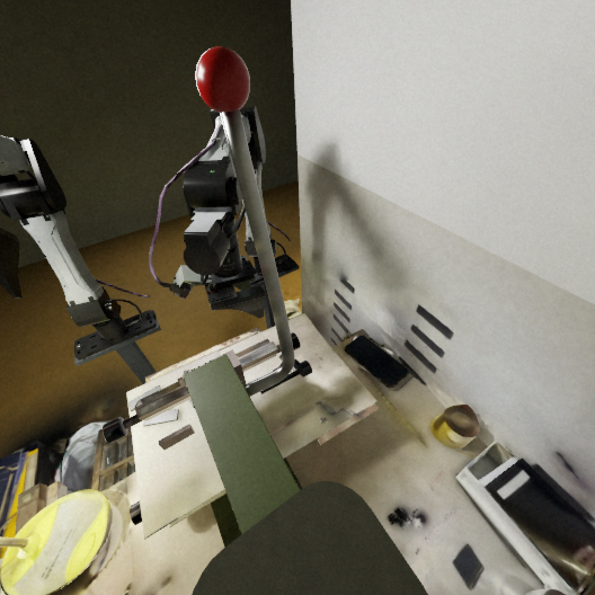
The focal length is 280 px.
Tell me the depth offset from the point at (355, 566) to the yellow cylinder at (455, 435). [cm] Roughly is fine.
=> Depth difference is 40 cm.
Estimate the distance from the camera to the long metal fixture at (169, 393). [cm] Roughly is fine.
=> It's roughly 47 cm from the lens.
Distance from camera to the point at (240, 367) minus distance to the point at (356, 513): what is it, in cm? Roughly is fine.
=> Roughly 17 cm farther from the camera.
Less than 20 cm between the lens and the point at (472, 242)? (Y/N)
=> N
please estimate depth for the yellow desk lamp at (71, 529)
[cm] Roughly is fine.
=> 53 cm, roughly.
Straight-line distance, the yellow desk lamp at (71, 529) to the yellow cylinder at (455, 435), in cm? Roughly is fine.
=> It's about 79 cm.
